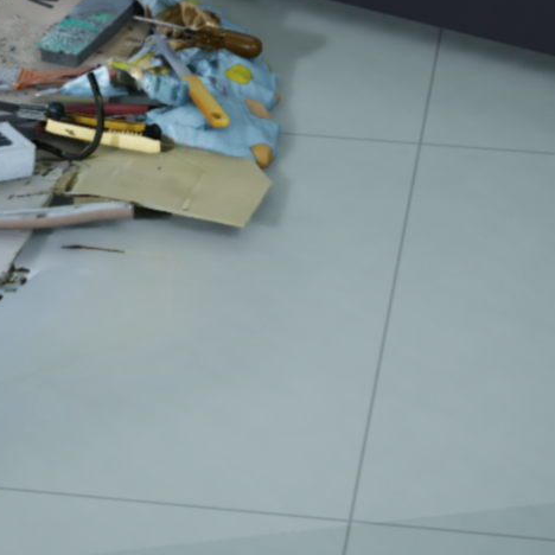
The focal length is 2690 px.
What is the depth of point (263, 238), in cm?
242.4
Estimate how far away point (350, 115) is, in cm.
262.5
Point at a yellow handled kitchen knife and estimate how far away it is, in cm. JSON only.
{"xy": [186, 75], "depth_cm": 260.8}
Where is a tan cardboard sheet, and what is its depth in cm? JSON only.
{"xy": [179, 185], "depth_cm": 245.9}
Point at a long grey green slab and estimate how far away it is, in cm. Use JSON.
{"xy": [114, 5], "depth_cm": 277.0}
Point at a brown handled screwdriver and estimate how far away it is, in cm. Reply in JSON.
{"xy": [210, 36], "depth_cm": 267.0}
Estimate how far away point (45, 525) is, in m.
2.058
